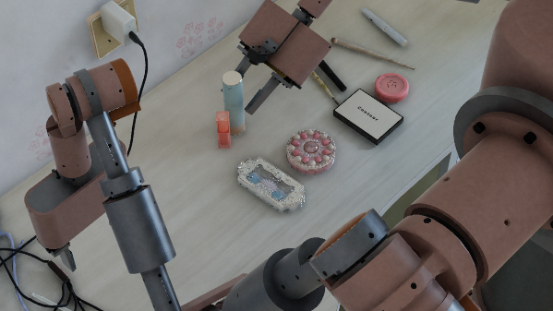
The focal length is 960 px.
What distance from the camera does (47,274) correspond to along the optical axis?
4.838 feet

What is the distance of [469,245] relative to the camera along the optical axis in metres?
0.844

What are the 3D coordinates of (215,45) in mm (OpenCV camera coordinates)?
(-113, -203, 1769)

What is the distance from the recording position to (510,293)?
1.298 metres

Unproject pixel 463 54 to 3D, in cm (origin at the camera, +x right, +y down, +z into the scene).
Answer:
(33.6, -18.1, 175.1)

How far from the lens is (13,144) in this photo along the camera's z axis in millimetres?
1508

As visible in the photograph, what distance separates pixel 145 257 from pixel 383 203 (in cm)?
56.3

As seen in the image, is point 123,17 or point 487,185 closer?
point 487,185

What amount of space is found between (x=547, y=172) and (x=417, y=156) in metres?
0.733

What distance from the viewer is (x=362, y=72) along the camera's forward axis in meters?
1.726

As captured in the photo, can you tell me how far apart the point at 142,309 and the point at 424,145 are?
54.4cm

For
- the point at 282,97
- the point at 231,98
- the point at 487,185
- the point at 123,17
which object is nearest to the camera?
the point at 487,185

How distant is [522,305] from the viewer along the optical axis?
1293 millimetres

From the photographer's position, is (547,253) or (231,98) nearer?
(547,253)

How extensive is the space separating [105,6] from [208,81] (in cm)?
31.2

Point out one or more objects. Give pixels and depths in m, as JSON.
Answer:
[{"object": "gold wall socket", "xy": [94, 22], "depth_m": 1.466}, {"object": "rectangular palette", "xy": [372, 122], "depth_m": 1.638}, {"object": "pink round compact", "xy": [303, 145], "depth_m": 1.597}]

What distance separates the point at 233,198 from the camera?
5.120ft

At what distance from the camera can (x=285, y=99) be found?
1689 mm
